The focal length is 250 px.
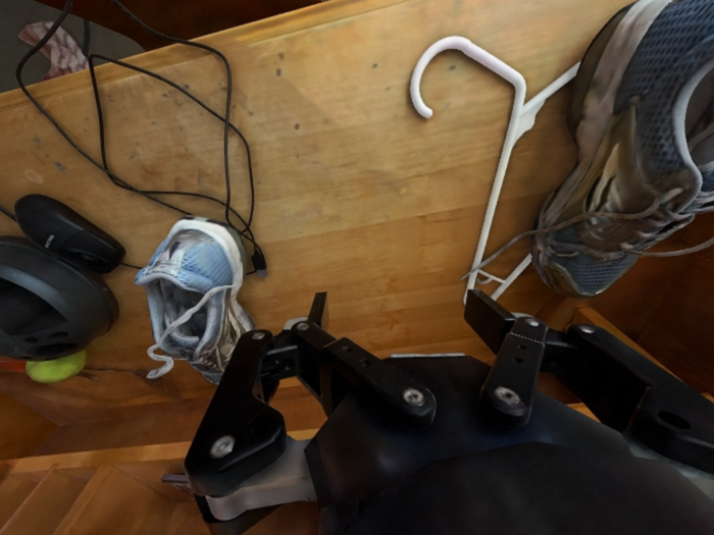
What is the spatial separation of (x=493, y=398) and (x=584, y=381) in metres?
0.074

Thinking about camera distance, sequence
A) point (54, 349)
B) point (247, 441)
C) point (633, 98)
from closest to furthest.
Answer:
point (247, 441), point (633, 98), point (54, 349)

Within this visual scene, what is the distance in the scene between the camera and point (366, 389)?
0.074m

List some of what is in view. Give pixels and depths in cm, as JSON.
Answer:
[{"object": "black cable", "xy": [258, 265], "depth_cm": 31.3}, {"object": "grey blue shoe", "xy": [197, 319], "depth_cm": 34.6}, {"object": "black computer mouse", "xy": [31, 213], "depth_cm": 24.7}, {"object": "white clothes hanger", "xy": [517, 127], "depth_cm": 25.3}]

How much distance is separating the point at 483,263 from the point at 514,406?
0.280 m

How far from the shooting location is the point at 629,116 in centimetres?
19.7

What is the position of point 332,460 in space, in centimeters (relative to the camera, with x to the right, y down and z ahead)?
(-0.6, 4.7, 5.8)

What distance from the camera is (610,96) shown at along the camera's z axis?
0.210 meters

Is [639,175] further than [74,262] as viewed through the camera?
No

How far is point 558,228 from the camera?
0.267 metres

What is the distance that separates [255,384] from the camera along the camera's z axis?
0.080 meters

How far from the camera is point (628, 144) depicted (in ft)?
0.655

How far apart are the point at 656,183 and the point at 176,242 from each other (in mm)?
381

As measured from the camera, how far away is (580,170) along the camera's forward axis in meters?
0.252

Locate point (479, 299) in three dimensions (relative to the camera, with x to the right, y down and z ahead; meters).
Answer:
(0.067, 0.018, 0.142)

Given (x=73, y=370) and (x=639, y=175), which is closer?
(x=639, y=175)

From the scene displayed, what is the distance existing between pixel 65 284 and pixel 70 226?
81 millimetres

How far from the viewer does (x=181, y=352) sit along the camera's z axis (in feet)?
0.891
